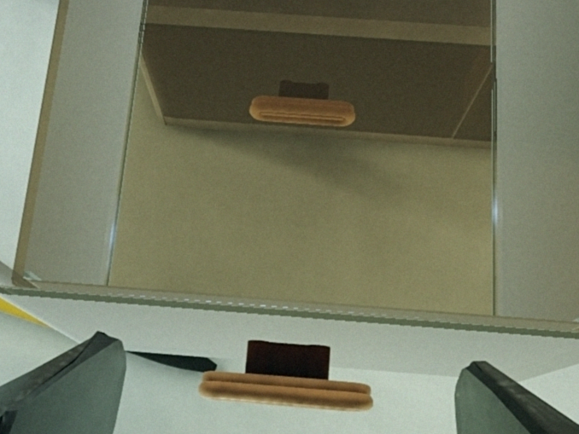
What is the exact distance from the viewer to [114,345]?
140mm

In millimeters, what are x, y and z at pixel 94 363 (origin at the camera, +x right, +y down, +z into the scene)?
(-36, 27, 125)

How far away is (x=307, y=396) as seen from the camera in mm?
133

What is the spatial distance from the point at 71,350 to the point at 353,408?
0.055 metres

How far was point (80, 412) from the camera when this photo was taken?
119mm

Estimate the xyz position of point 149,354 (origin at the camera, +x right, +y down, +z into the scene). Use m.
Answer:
(-0.049, 0.048, 0.239)

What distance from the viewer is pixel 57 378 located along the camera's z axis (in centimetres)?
10.9

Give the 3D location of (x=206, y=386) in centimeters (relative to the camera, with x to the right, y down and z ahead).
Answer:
(-1.6, 3.4, 13.4)

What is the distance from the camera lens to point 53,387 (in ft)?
0.343

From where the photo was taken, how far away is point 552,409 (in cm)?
11.1

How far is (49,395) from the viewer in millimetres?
103

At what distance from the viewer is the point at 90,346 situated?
0.430 feet

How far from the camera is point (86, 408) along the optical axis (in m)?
0.123
